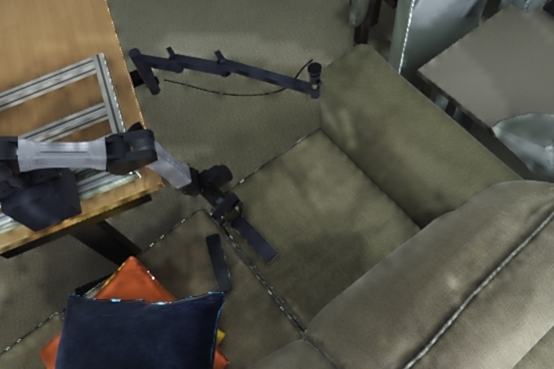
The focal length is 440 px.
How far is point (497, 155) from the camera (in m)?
1.953
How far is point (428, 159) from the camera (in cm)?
119.2
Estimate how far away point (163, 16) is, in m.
2.649
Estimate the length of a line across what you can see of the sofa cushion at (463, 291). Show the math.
Actual span ≈ 38.3 cm
Edges: (413, 236), (522, 356)
Apparent span = √((522 - 413)² + (356 - 236)²) = 162 px
